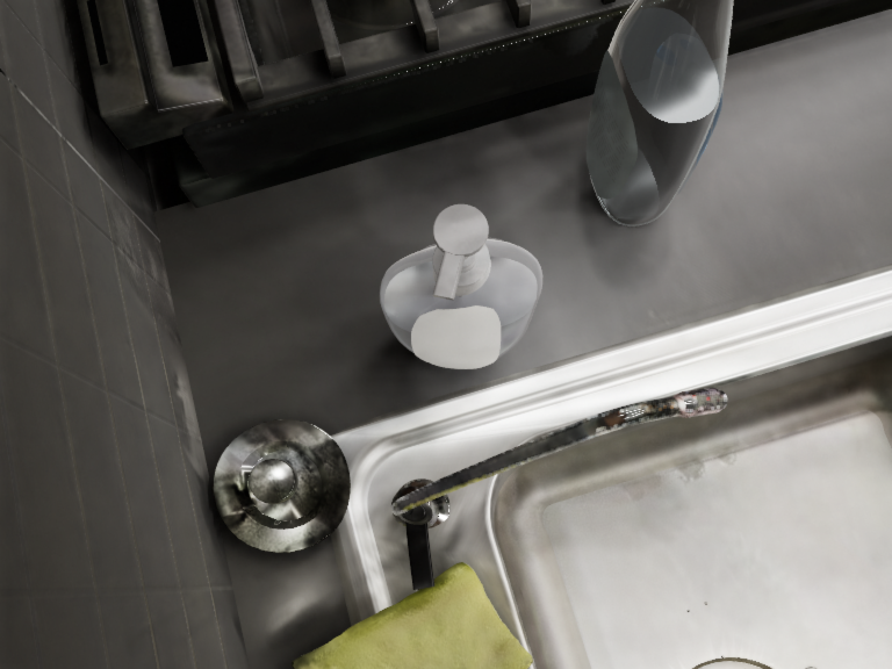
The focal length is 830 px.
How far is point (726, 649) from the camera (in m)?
0.608
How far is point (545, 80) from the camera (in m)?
0.558
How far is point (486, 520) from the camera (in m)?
0.508
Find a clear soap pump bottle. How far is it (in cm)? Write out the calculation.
Pixel: (418, 323)
Opposite edges: (384, 313), (538, 297)
Size in the image = √((538 − 384)² + (313 − 297)²) = 155 px
True size ≈ 8.6 cm
Depth = focal length × true size ÷ size in the image = 830 × 8.6 ÷ 155 = 46.1 cm
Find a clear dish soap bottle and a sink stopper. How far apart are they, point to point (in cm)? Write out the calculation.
Clear dish soap bottle: pixel (630, 175), depth ≈ 49.9 cm
Sink stopper: pixel (258, 490), depth ≈ 48.1 cm
Offset in the image plane ≈ 28.9 cm
Depth offset = 49.9 − 48.1 = 1.8 cm
Distance = √(offset in the image plane² + depth offset²) = √(28.9² + 1.8²) = 29.0 cm
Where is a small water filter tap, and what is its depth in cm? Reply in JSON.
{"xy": [405, 502], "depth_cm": 40.0}
